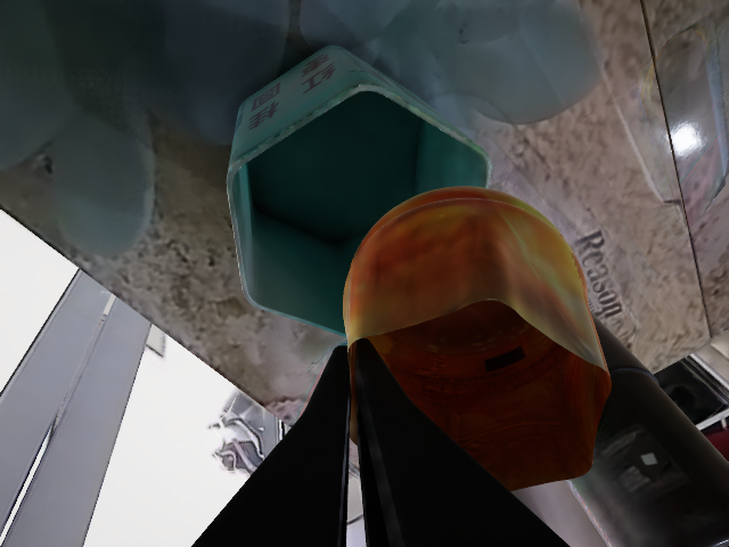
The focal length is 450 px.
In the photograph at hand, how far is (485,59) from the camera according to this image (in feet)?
0.774

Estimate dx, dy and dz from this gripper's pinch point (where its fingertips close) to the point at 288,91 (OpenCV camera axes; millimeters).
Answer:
(-28, -97, 70)

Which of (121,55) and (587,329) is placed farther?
(121,55)

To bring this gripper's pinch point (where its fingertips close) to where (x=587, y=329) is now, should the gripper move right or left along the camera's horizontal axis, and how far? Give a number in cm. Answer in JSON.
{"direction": "right", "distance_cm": 5.1}

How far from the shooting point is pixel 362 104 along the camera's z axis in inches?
9.14

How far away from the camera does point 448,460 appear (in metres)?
0.061

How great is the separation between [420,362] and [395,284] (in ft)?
0.213

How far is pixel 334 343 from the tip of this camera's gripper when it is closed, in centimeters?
20.9

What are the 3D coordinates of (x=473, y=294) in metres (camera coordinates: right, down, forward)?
(0.021, 0.004, 0.085)

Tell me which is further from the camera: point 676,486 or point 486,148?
point 486,148

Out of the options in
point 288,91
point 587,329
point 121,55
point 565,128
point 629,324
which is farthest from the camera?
point 629,324

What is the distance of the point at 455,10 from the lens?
22.1cm

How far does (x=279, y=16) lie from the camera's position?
20.8 centimetres

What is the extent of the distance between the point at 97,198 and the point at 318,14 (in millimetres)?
147

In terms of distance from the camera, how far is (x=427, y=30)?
22.3 cm

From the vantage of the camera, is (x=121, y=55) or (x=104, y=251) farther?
(x=104, y=251)

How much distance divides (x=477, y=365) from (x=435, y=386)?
0.018 m

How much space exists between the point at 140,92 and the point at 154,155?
30 millimetres

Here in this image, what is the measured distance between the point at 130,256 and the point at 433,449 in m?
0.244

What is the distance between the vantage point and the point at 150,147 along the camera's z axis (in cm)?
22.9

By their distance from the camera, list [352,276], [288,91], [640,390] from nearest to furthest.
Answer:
1. [352,276]
2. [288,91]
3. [640,390]

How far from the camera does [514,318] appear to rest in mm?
155

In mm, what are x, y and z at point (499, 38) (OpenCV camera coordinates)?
(69, -121, 231)

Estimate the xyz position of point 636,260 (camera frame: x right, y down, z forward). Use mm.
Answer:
(201, -10, 332)

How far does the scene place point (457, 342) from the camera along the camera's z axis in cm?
16.2

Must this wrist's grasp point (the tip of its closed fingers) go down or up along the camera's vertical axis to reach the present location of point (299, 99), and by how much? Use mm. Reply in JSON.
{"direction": "up", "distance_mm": 87}
